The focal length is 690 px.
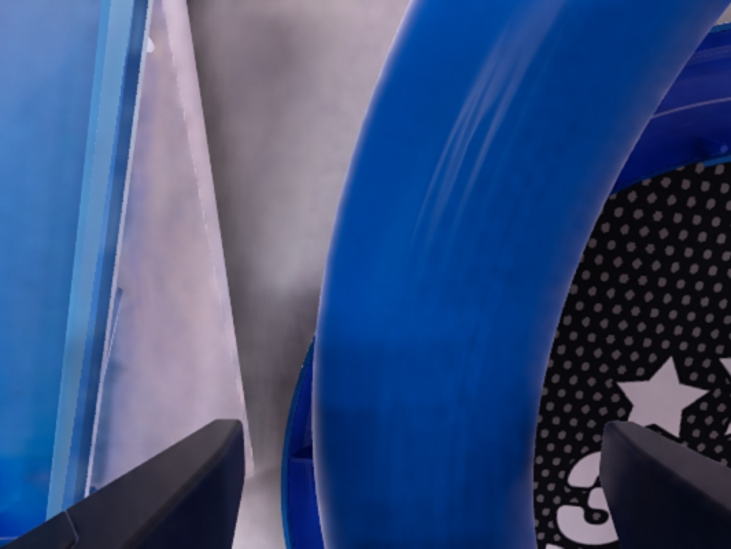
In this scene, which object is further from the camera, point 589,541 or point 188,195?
point 589,541

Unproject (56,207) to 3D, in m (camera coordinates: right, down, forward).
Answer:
(-0.080, -0.017, 0.180)

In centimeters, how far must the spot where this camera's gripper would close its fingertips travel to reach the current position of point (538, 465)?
12.5

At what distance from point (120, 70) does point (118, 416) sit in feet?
0.407

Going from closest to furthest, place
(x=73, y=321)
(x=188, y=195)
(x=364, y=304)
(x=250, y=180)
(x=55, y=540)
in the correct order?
(x=55, y=540), (x=364, y=304), (x=73, y=321), (x=188, y=195), (x=250, y=180)

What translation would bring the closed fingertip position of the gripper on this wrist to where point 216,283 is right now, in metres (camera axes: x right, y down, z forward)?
(-0.052, -0.026, 0.087)

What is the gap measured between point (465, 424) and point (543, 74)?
0.153ft

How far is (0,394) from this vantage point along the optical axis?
0.636 ft

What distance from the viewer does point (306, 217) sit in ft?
0.708

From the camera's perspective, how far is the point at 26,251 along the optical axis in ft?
0.599

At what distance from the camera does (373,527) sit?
102mm

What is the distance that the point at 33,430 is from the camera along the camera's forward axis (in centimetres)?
19.9

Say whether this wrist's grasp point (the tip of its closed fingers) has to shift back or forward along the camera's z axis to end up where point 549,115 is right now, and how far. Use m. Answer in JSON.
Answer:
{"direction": "back", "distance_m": 0.029}

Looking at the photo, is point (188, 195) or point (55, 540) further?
point (188, 195)

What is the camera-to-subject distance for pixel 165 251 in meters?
0.191

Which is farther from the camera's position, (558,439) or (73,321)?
(558,439)

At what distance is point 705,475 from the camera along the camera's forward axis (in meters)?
0.085

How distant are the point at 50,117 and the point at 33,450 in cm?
9.6

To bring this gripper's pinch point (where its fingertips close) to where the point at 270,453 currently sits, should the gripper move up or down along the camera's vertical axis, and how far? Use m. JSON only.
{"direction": "down", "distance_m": 0.035}

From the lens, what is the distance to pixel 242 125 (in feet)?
0.680

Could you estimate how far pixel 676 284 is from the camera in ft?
0.658

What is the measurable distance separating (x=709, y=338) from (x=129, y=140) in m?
0.174

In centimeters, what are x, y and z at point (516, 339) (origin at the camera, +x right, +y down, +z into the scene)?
(2.0, 0.9, 9.3)

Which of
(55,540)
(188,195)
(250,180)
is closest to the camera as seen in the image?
(55,540)

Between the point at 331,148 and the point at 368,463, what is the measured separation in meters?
0.128

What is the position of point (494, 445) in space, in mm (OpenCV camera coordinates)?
(18, 24, 98)

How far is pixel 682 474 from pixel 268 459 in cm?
18.0
